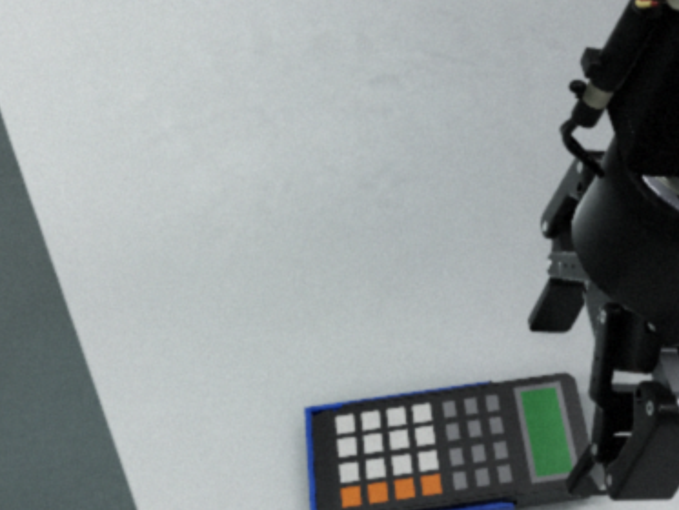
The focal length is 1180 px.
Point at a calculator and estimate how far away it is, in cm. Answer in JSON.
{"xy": [364, 481], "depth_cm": 57.3}
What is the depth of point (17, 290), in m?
1.622
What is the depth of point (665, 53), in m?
0.369
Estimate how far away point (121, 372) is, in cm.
64.1
